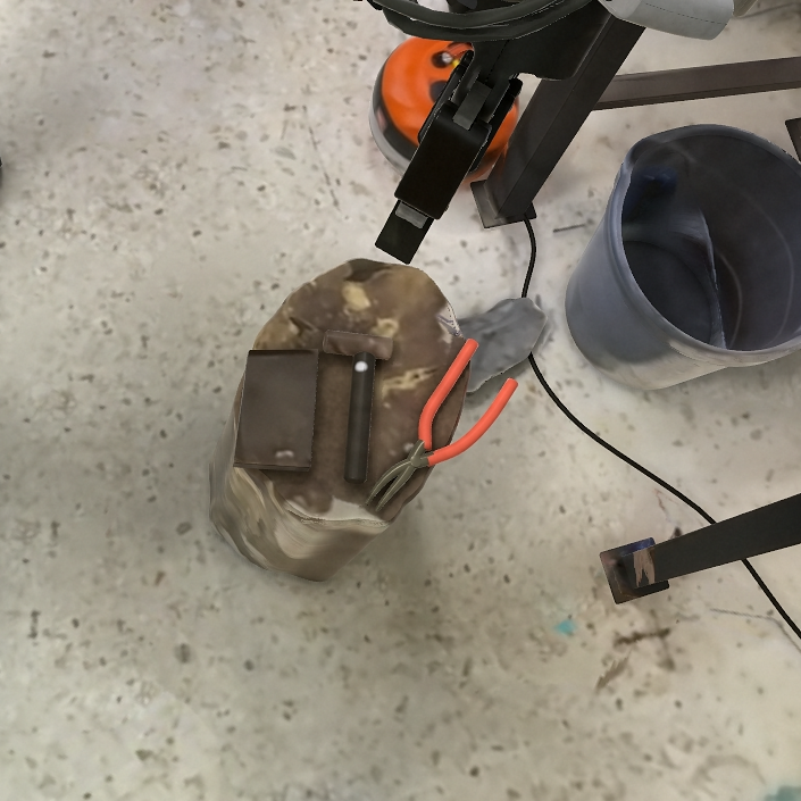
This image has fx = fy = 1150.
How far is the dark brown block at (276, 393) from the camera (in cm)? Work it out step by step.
Actual size ~ 10.9 cm
Edges: (271, 469), (279, 350)
Size in the image = sqrt((279 - 271)**2 + (469 - 350)**2) = 119 px
Distance = focal length * actual size / size in the image = 1150 * 10.9 / 119 = 105.3 cm
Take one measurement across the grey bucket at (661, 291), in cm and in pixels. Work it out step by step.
Actual size ~ 29.3 cm
Edges: (667, 130), (726, 366)
Size in the image = sqrt((726 - 667)**2 + (366 - 130)**2) = 243 px
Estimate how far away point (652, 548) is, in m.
1.39
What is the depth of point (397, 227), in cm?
61.8
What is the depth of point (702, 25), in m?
0.50
